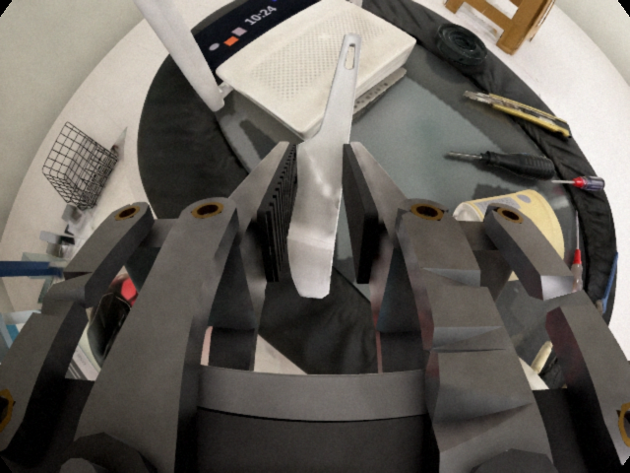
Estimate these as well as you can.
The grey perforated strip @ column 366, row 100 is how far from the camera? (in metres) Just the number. 0.197
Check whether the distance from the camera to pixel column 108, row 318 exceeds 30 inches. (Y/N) N
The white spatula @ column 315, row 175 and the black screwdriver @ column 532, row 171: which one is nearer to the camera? white spatula
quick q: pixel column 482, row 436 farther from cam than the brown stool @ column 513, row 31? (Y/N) N
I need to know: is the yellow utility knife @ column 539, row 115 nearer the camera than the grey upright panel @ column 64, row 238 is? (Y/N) Y
